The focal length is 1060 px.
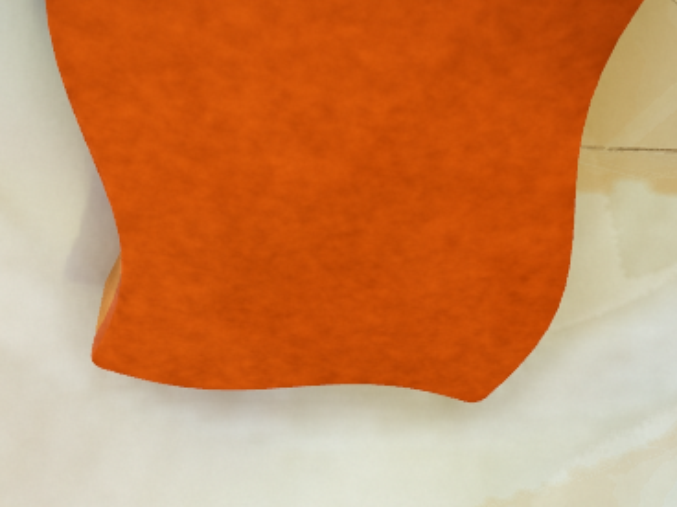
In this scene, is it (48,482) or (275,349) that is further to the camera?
(48,482)

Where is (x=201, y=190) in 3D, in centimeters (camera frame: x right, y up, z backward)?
(-2.0, 0.9, -15.4)

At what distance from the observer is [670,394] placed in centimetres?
21.1

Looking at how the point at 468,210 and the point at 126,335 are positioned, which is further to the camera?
the point at 126,335

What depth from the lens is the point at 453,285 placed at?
0.17m

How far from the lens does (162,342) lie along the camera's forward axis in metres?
0.18

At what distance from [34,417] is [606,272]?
0.383 feet

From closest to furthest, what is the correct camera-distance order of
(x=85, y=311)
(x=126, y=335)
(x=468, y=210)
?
(x=468, y=210) → (x=126, y=335) → (x=85, y=311)

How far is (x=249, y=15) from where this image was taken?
132 mm

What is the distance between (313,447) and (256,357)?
1.93 inches

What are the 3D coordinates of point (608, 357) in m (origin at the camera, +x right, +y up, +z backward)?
(0.054, -0.021, -0.212)

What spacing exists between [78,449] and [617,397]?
11.2 centimetres

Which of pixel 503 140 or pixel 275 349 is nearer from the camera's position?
pixel 503 140

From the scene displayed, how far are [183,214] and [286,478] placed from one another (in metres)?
0.09

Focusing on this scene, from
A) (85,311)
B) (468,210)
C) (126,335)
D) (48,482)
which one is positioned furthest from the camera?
(48,482)

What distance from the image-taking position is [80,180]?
18.1 cm

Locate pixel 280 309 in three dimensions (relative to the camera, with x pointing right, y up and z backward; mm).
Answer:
(-10, -9, -175)

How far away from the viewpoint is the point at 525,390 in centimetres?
21.9

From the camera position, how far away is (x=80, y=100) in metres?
0.14

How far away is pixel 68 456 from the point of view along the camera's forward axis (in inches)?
8.73

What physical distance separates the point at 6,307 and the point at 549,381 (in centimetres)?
10.8

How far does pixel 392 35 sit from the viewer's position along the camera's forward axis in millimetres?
134

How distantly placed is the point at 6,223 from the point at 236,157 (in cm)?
6.0
